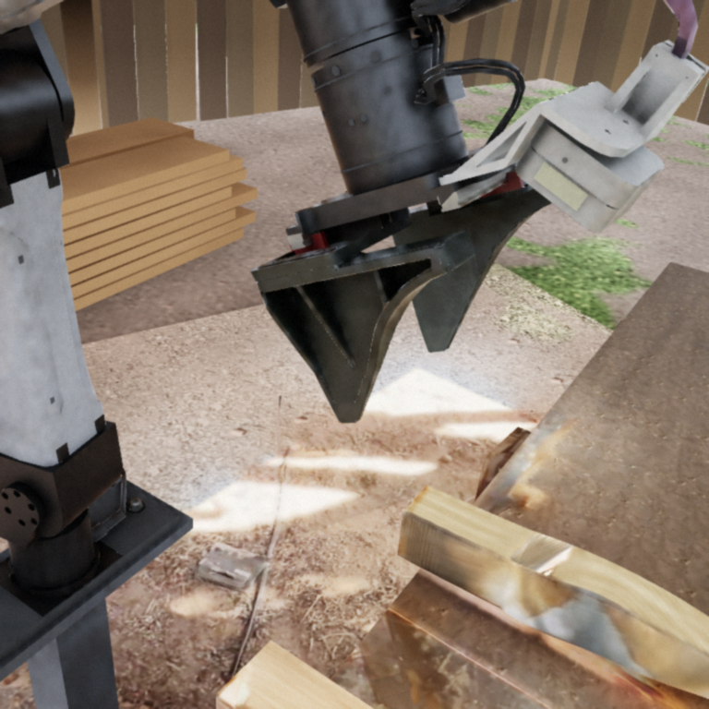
How much distance separates the camera from the grey block @ (238, 571)? Tell me briefly. Roughly 65.4 inches from the viewpoint.
How much distance separates the camera from the curved wooden leg @ (436, 522)? Tell me briefly. Roughly 26.9 inches from the viewpoint.
How much distance separates the camera from the surface at (548, 137)? Tell me briefly. Roughly 11.1 inches from the viewpoint.
How much distance separates the camera from the surface at (366, 12)? Tell me briefly. Roughly 12.4 inches from the viewpoint.
How much distance separates the camera from the surface at (8, 424)? Tell me briefly. Roughly 21.2 inches from the viewpoint.
How much distance separates the camera from the surface at (72, 633)? Tell me briefly. Roughly 26.2 inches from the viewpoint.
Check which of the surface at (372, 269) and the surface at (125, 552) is farther from the camera. Tell me briefly. The surface at (125, 552) is further away.
Kindly provide the distance between the grey block @ (238, 571) and the surface at (366, 12). Tell me briefly. It comes to 58.7 inches.
